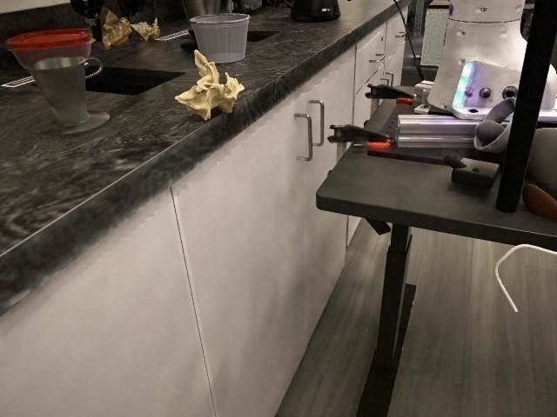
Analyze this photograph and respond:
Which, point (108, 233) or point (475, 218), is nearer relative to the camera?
point (108, 233)

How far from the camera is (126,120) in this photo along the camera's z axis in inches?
22.70

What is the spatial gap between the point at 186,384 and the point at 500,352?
102.1 centimetres

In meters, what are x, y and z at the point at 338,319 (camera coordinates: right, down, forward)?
(0.198, 0.364, 1.406)

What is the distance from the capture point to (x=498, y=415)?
110.0 cm

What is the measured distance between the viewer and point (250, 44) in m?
0.993

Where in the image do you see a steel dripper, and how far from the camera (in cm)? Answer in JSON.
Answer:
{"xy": [66, 80], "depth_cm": 52.0}

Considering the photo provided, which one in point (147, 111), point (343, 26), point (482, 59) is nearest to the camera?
point (147, 111)

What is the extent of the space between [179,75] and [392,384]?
0.895 meters

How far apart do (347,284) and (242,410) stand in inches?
29.48

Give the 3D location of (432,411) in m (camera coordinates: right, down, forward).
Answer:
(0.403, 0.530, 1.118)

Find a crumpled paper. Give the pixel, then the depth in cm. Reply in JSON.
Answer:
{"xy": [144, 28], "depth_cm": 107.8}

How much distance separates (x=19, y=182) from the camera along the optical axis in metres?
0.428

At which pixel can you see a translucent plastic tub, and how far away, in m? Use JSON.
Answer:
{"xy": [229, 31], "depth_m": 0.804}

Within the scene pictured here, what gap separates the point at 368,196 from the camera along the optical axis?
626 mm

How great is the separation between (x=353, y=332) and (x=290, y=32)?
2.978 ft

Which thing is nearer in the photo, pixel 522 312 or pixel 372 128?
pixel 372 128

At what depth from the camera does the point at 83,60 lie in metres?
0.543

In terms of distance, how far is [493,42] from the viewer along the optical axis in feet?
2.205

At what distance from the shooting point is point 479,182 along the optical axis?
1.943 ft
